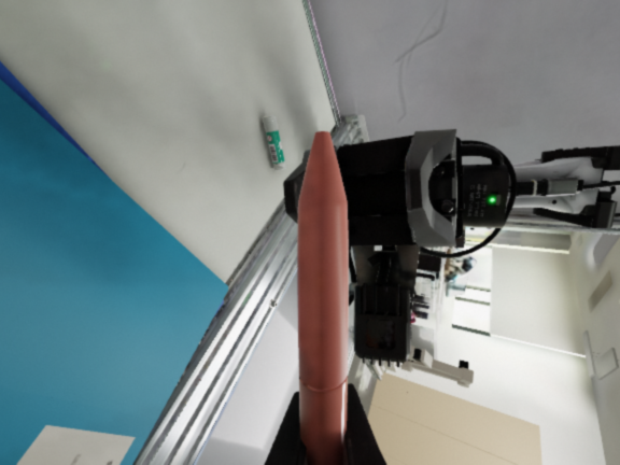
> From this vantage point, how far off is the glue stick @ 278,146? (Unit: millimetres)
About 415 millimetres
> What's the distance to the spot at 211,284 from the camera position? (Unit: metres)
About 0.336 metres
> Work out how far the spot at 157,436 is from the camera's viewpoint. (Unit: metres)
About 0.297 metres
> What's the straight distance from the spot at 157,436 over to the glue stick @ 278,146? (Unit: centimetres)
About 39.2 centimetres
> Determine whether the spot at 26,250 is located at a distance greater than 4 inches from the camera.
Yes
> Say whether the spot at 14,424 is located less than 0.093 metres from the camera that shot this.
No
